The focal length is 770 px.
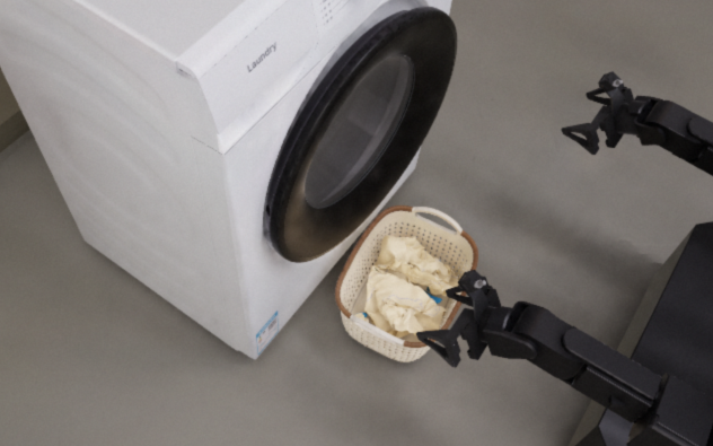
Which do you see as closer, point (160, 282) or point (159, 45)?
point (159, 45)

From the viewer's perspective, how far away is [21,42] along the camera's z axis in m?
1.082

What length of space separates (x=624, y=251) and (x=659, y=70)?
0.598 meters

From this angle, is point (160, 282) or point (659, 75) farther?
point (659, 75)

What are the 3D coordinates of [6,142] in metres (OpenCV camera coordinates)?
(-0.821, -0.188, 1.794)

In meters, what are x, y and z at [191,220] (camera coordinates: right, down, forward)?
(-0.255, -0.003, 1.179)

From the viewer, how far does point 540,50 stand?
207.4cm

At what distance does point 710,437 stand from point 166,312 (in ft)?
3.459

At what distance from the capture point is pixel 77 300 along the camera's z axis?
1617 mm

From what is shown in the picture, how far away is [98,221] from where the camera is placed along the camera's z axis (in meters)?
1.501

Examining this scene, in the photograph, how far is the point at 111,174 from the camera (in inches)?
49.07

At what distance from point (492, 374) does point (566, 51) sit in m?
0.967

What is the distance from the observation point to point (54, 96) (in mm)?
1149

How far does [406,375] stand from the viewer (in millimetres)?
1569

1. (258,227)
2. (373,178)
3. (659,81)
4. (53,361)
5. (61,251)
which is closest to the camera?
(258,227)

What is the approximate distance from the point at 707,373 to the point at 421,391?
53.5 cm

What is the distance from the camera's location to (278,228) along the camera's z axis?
1.155 m
